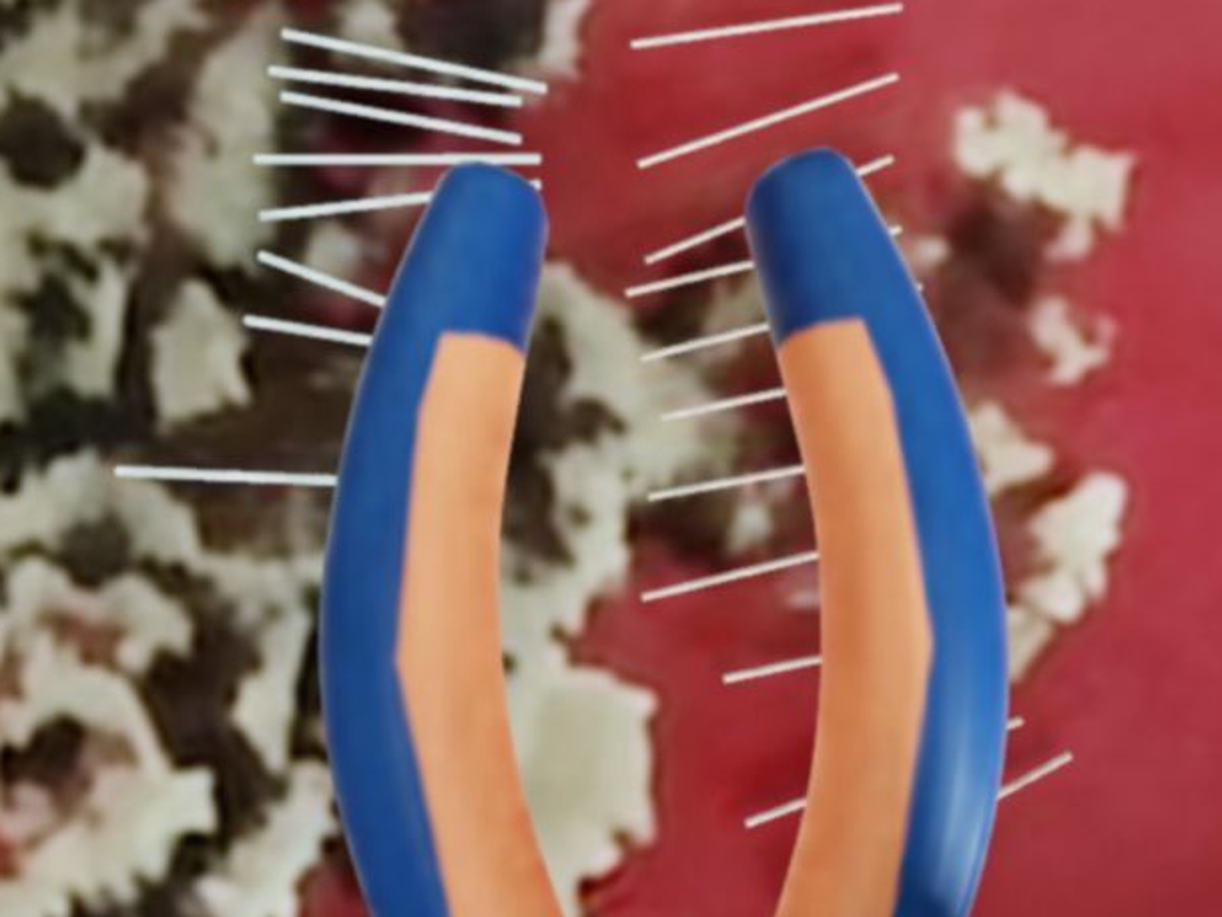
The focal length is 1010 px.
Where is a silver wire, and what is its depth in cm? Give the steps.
Position in the image: (446, 69)
Opposite edges: (281, 32), (547, 89)
Size in the image = √((547 − 281)² + (89 − 32)²) = 272 px
True size ≈ 3.7 cm
Distance from the camera = focal length × true size ÷ size in the image = 1010 × 3.7 ÷ 272 = 13.7 cm
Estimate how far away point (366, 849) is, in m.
0.08
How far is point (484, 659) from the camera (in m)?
0.09
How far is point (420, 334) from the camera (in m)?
0.08
